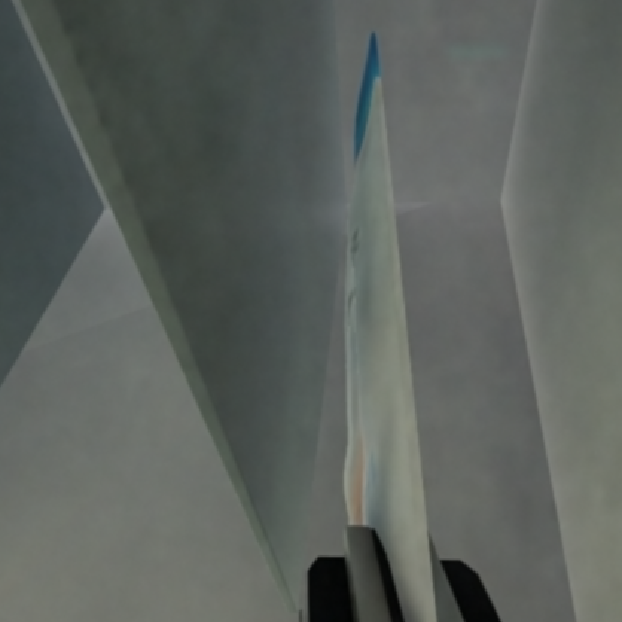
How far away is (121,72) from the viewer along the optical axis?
88 millimetres

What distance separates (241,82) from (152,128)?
2.50 inches

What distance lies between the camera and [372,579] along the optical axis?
0.294 feet

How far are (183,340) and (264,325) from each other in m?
0.068

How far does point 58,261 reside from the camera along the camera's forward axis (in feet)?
1.428

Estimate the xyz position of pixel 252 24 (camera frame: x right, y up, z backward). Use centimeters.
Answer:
(-1.7, 8.3, -16.4)

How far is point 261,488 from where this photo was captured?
0.183m

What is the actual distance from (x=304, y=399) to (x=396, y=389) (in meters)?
0.167

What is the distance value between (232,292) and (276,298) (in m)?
0.054

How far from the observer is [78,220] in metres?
0.461

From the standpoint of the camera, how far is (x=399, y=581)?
0.088m

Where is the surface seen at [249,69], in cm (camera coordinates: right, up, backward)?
(-1.8, 6.9, -16.1)

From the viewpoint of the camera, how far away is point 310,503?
0.957 feet

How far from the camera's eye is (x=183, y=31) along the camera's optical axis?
113mm

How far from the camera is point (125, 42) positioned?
0.089 meters

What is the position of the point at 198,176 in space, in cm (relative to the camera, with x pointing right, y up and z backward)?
(-2.4, 2.9, -12.2)

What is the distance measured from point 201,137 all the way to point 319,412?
22.1cm
